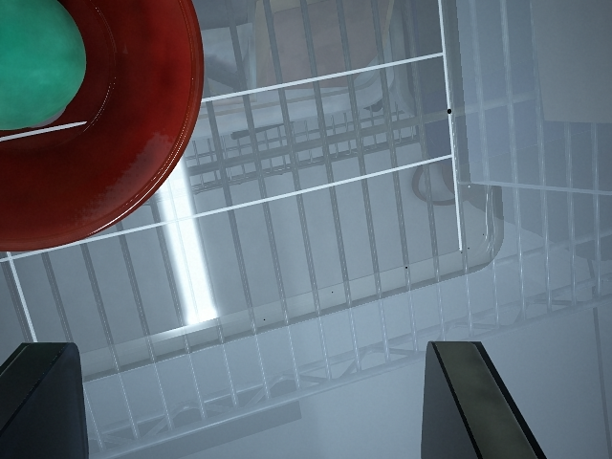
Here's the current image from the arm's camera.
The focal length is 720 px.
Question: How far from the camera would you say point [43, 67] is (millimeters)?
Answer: 288 millimeters

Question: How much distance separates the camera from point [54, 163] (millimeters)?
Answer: 350 millimeters

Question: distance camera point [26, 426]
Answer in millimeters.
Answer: 83 millimeters

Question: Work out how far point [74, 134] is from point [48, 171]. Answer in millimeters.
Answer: 23 millimeters

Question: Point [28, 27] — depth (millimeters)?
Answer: 285 millimeters

